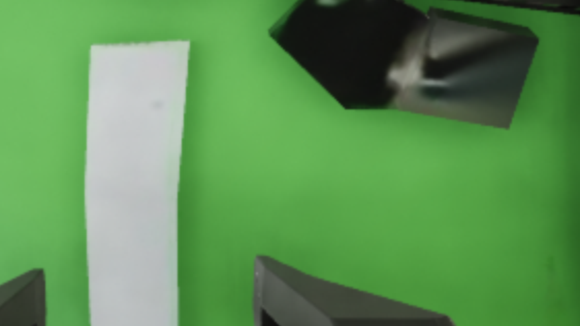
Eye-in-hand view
Find the depth of the white strip seen at x=135, y=89.
Answer:
Approximately 199 millimetres.
Work out how far the small black electronic component seen at x=382, y=46 is from the camera's viewpoint.
Answer:
About 200 millimetres from the camera.
What distance is pixel x=114, y=170 from the camera at?
Answer:
The depth is 205 millimetres.
Depth of pixel x=114, y=283 from the viewer?
Answer:
217 millimetres, roughly.
How far away from the viewer does pixel x=283, y=46 sit?
Answer:
Its depth is about 197 millimetres.
does the camera sit more than 89 millimetres from pixel x=93, y=254
(yes/no)
Answer:
yes
Find the depth of pixel x=401, y=56.
Answer:
The camera is 202 millimetres from pixel x=401, y=56.
